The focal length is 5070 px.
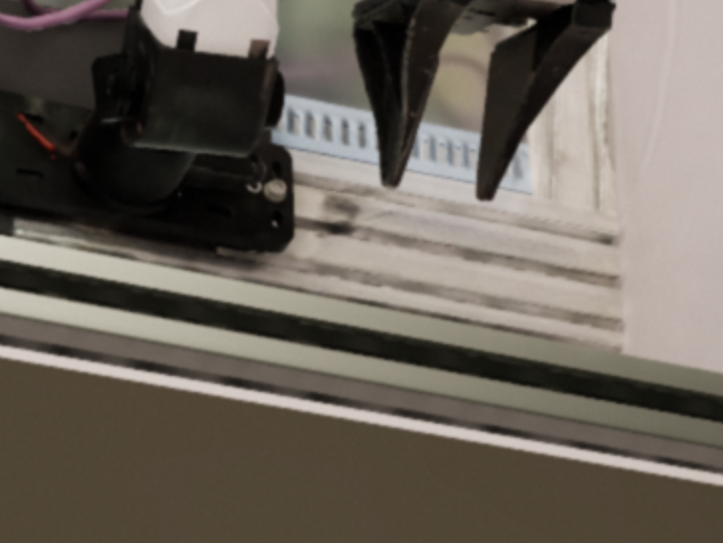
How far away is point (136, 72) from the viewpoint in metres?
2.708

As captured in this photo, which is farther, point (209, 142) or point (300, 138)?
point (300, 138)

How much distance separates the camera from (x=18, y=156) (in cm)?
280.6

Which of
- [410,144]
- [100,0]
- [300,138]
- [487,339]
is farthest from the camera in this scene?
[300,138]

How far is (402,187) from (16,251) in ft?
4.563

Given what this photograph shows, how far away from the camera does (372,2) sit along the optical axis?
2.378 metres

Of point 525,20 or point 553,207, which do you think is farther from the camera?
point 553,207

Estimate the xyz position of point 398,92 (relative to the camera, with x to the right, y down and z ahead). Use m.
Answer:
(0.017, -0.084, 2.381)

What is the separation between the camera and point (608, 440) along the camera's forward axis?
158.6 centimetres

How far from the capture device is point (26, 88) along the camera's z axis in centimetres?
283.8

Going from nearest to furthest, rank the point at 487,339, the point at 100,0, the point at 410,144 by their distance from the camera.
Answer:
the point at 487,339, the point at 410,144, the point at 100,0

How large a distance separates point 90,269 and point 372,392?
0.096m

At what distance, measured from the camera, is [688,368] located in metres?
1.605

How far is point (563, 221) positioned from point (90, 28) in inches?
11.85

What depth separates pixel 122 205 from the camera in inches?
110.40

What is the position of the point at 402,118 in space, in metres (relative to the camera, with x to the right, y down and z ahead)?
(0.019, -0.072, 2.370)

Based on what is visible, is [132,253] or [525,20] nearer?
[525,20]

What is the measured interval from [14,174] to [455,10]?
0.535 meters

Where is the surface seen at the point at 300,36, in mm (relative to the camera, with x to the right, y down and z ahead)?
(-35, -137, 2953)

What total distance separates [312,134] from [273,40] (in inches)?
8.35

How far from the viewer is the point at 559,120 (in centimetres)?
299.0

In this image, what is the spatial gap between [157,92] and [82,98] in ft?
0.523

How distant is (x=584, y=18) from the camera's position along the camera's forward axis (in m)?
2.337
